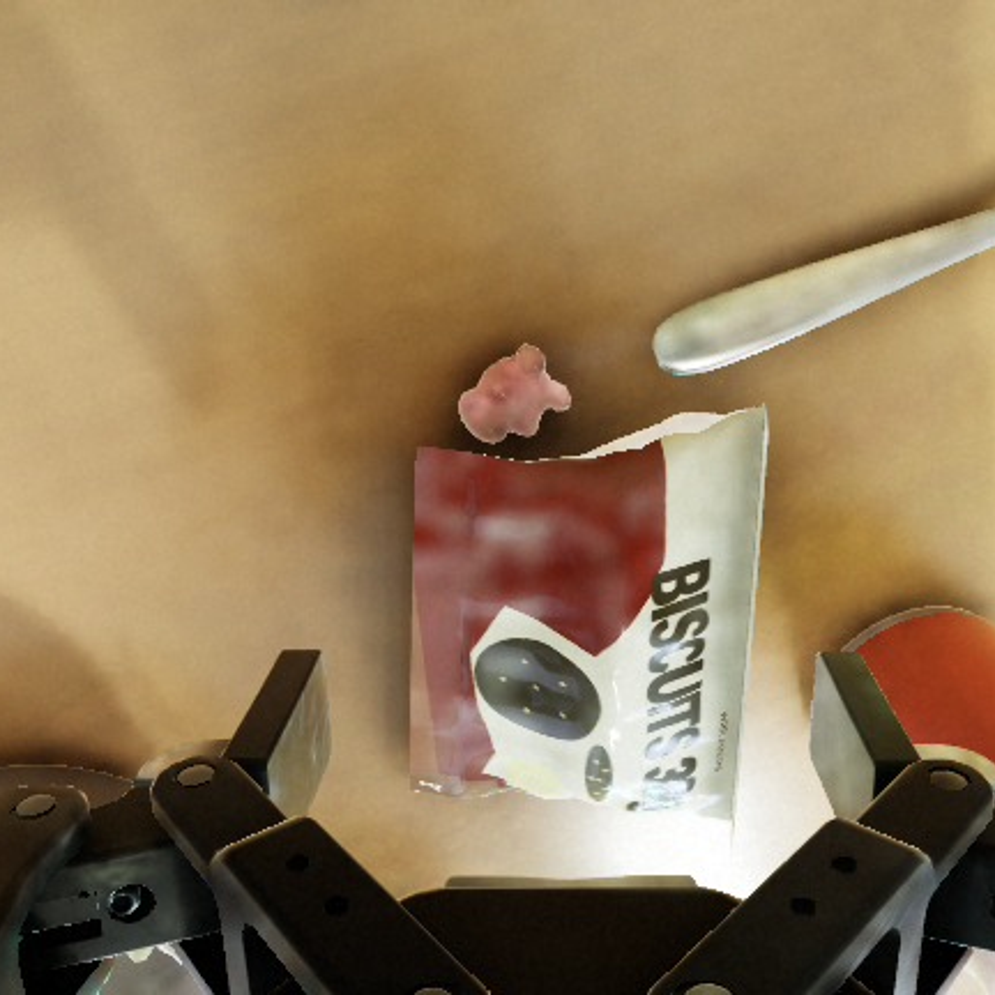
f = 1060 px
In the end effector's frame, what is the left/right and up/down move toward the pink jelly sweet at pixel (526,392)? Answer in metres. Left 0.01 metres, up 0.05 metres
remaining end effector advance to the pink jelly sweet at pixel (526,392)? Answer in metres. Around 0.02 metres
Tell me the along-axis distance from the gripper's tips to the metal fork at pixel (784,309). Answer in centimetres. Around 3 centimetres
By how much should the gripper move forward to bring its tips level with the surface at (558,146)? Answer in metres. Around 0.02 metres
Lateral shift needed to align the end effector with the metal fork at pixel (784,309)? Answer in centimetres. Right 4 centimetres
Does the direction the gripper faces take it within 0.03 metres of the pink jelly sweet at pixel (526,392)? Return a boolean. False
